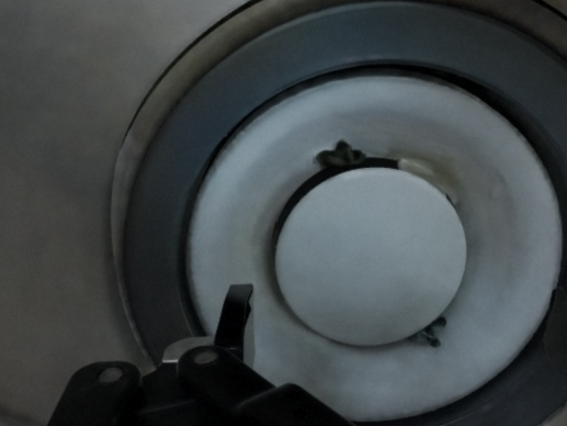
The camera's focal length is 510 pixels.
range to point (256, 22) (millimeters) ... 162
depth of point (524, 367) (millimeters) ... 203
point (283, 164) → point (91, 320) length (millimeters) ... 94
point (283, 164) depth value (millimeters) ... 195
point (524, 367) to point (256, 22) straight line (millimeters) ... 165
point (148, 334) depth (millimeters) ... 195
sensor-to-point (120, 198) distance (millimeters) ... 178
